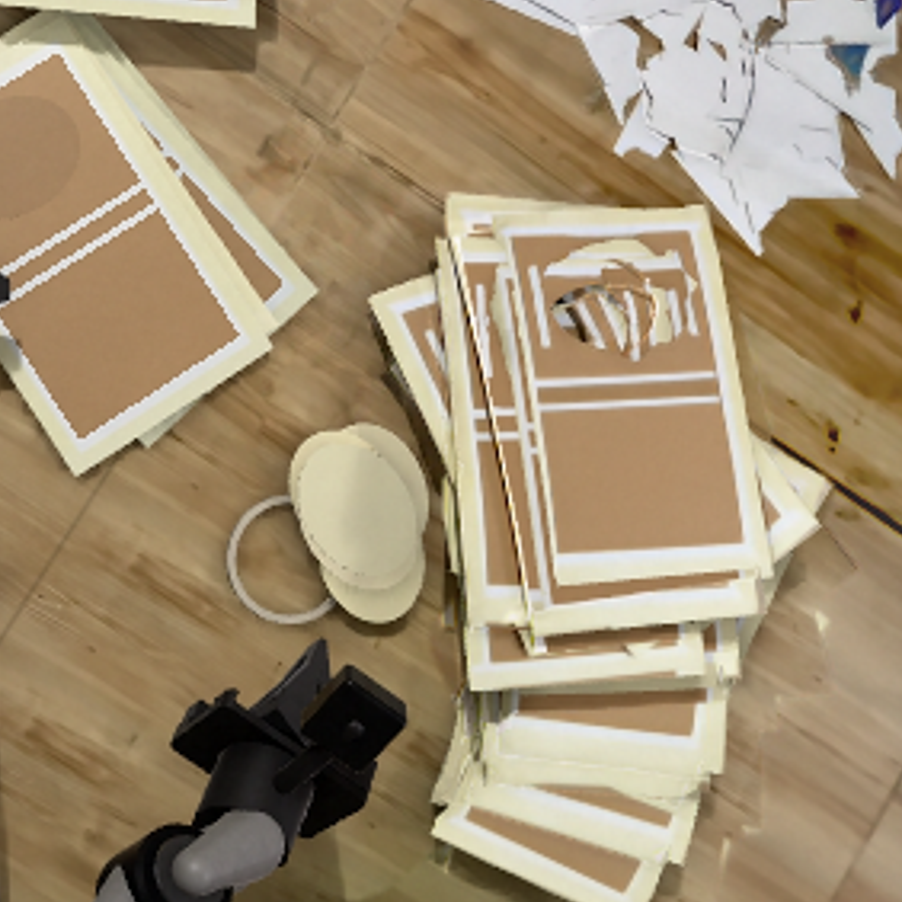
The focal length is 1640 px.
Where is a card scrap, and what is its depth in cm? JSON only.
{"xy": [702, 59], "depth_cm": 118.4}
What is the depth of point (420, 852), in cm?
113.9
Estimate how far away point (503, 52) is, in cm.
116.1
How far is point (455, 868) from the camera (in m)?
1.144
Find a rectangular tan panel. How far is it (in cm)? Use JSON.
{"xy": [14, 171], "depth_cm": 108.9}
